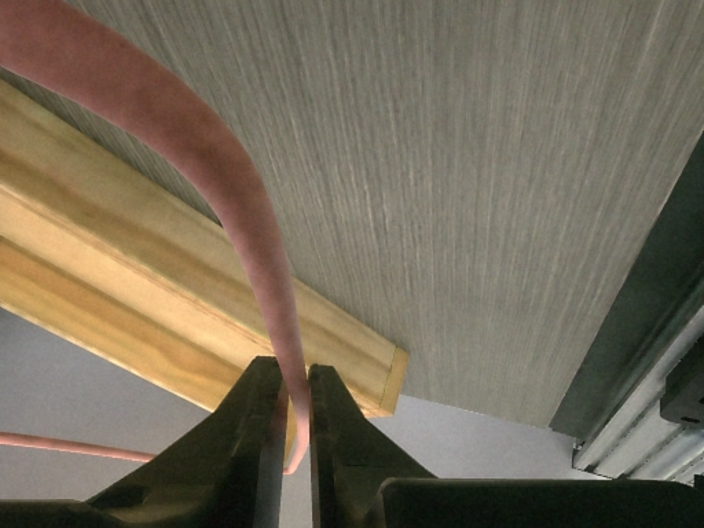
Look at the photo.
[request] For the spot at [554, 351] and the spot at [688, 330], which is farther from the camera?
[reply] the spot at [554, 351]
[request] Find the distance between the thin pink hanger at pixel [230, 184] and the spot at [688, 330]. I need it in meters. No need to be exact.
[reply] roughly 0.36 meters
[request] Of the thin pink hanger at pixel [230, 184] and the spot at [503, 360], which one is farther from the camera?
[reply] the spot at [503, 360]
[request] Length of the straight line joining the spot at [554, 351] and the spot at [503, 360]? I need it in meters. No need to be exact.
[reply] roughly 0.04 meters
[request] How far away from the viewer does the spot at [371, 132] sit? I need it in meters. No need to be exact.
[reply] roughly 0.28 meters
[request] Where along the depth axis is the spot at [334, 360], counting from the camera? I need it in meters. No need to be exact.
[reply] roughly 0.42 meters
[request] What is the direct line distance between the spot at [371, 132] and the spot at [308, 325]? I need it in meters. No need to be exact.
[reply] roughly 0.18 meters
[request] Along the viewing direction, how far away is the spot at [95, 447]? I need it in meters. No need to be exact.
[reply] roughly 0.25 meters
